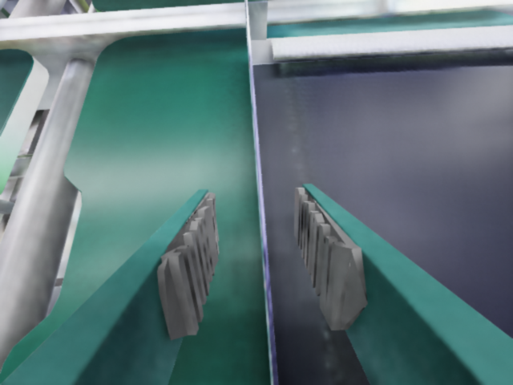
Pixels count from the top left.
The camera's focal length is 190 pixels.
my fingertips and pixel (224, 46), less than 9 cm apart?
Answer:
nope
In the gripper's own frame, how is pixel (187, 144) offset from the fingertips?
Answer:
left by 5.8 cm / up by 2.1 cm / forward by 9.7 cm
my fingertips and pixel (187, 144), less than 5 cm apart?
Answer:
nope
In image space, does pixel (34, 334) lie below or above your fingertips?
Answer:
below
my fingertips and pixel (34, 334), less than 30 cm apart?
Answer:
yep
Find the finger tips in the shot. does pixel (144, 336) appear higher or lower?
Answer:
lower
